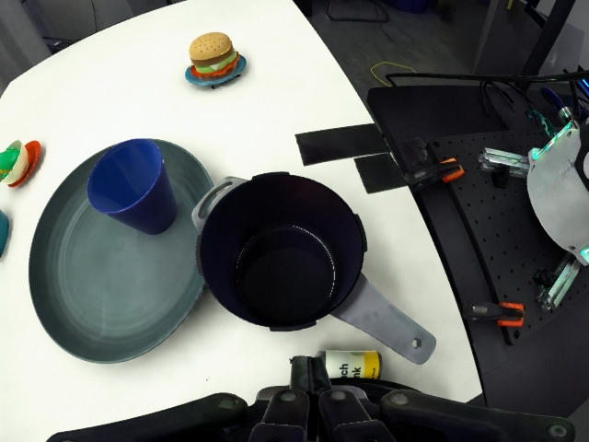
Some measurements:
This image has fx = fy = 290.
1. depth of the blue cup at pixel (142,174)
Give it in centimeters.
26.8
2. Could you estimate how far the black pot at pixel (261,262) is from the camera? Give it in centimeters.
26.7
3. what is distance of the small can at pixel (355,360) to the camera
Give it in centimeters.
20.5
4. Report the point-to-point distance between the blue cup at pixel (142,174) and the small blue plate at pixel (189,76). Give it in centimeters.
21.1
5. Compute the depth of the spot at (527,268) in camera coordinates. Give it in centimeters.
28.6
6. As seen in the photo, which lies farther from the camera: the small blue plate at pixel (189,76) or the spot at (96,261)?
small blue plate at pixel (189,76)
